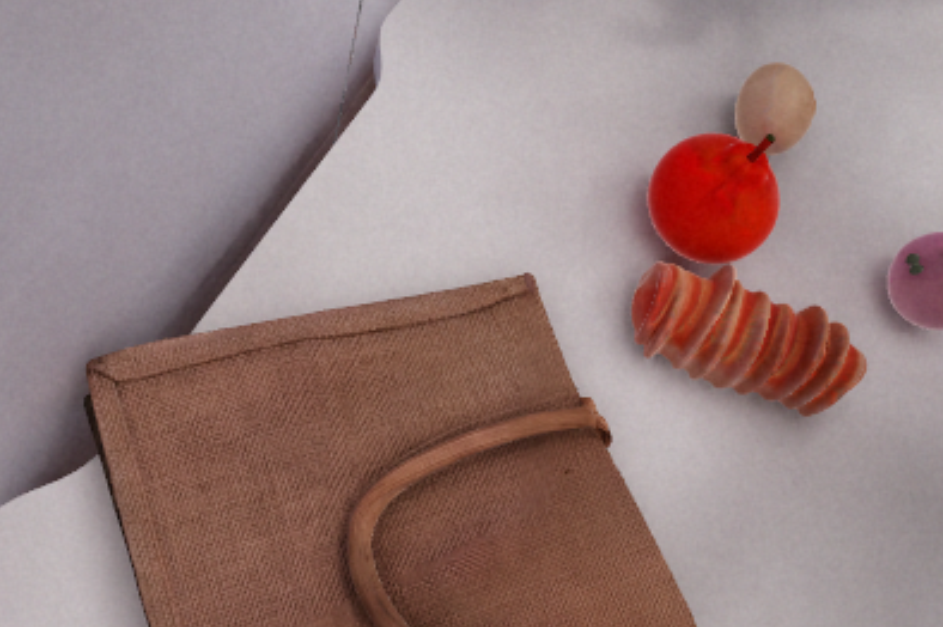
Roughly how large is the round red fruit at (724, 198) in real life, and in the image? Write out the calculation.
Actual size ≈ 7.9 cm
Opposite edges: (646, 198), (780, 198)
Size in the image = 780 - 646 = 134 px
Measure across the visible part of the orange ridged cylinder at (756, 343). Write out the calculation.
Actual size ≈ 13.8 cm
Opposite edges: (636, 286), (851, 388)
Size in the image = √((851 - 636)² + (388 - 286)²) = 238 px
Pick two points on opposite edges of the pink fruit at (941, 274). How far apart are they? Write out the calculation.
Actual size ≈ 6.2 cm
Opposite edges: (941, 232), (941, 329)
Size in the image = 329 - 232 = 97 px
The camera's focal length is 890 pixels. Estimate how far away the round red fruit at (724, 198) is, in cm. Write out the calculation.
Distance from the camera = focal length × actual size / size in the image = 890 × 7.9 / 134 = 52.5 cm
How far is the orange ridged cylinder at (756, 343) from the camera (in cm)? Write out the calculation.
Distance from the camera = focal length × actual size / size in the image = 890 × 13.8 / 238 = 51.6 cm
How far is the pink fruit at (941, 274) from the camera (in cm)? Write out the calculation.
Distance from the camera = focal length × actual size / size in the image = 890 × 6.2 / 97 = 56.9 cm
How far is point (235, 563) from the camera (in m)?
0.430
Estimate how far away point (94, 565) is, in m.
0.438
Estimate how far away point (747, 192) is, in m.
0.534
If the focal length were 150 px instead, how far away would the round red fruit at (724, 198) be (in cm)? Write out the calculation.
Distance from the camera = focal length × actual size / size in the image = 150 × 7.9 / 134 = 8.8 cm
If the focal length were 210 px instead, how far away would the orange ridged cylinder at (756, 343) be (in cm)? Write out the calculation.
Distance from the camera = focal length × actual size / size in the image = 210 × 13.8 / 238 = 12.2 cm
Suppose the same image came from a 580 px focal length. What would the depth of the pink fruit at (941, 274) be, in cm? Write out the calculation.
Distance from the camera = focal length × actual size / size in the image = 580 × 6.2 / 97 = 37.1 cm
